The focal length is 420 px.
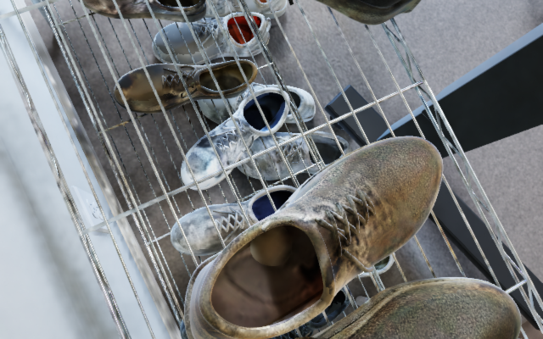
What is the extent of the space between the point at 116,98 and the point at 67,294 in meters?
0.476

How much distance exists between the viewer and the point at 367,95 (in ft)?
3.607

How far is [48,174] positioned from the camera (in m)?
0.563

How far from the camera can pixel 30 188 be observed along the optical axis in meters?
0.466

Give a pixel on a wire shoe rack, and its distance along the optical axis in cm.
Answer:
(96, 266), 39.0 cm

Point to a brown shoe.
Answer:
[406,180]

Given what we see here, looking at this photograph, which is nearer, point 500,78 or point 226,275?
point 226,275

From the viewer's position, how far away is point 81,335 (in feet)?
1.348

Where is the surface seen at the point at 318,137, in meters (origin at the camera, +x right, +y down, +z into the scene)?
(0.111, -0.075, 0.996)

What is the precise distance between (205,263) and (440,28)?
1070mm

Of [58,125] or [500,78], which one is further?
[58,125]

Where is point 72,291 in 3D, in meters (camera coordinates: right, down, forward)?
(-0.208, 0.128, 0.442)

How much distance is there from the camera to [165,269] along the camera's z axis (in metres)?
0.944

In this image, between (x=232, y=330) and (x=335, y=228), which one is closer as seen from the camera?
(x=232, y=330)

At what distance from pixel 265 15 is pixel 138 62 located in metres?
0.339

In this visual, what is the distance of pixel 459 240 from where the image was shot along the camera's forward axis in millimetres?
934

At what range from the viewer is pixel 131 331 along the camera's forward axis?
58.7cm

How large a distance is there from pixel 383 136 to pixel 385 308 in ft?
1.923

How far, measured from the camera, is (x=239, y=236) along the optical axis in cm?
33.2
